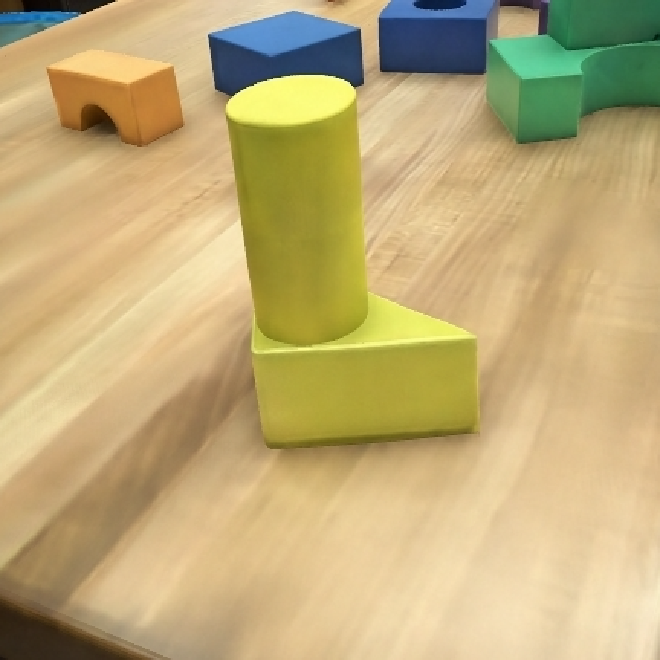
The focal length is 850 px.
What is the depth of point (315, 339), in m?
0.272
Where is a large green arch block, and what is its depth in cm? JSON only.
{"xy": [541, 72], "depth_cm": 47.5}
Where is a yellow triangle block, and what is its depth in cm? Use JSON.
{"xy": [364, 397], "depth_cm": 28.2}
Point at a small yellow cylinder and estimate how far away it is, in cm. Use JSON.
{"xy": [292, 292], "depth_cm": 26.1}
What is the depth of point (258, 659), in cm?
22.6
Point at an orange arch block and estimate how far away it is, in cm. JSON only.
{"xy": [116, 95], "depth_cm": 50.8}
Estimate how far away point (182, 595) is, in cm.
24.4
